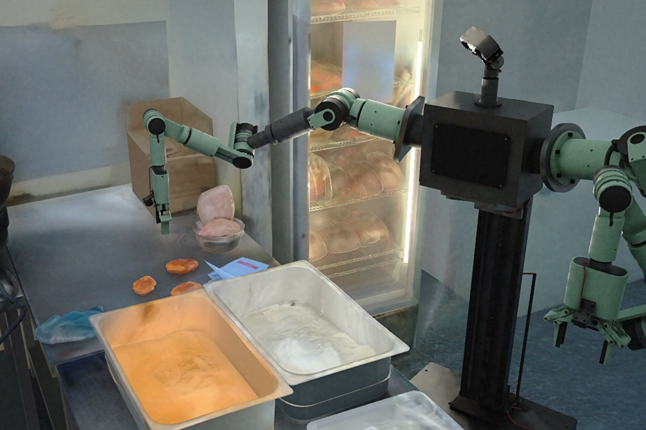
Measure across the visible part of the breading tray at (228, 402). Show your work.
Physical size ~ 32.8 cm
Opposite edges: (127, 405), (250, 340)
Size in pixels = sqrt((250 - 127)**2 + (405 - 340)**2) = 139 px
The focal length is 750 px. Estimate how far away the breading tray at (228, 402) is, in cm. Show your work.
Distance = focal length * physical size / size in pixels = 750 * 32.8 / 139 = 177.0 cm
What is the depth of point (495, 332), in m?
2.361
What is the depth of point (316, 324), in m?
2.091
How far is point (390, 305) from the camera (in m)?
3.239
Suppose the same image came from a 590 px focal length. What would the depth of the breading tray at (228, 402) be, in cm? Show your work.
Distance = focal length * physical size / size in pixels = 590 * 32.8 / 139 = 139.2 cm
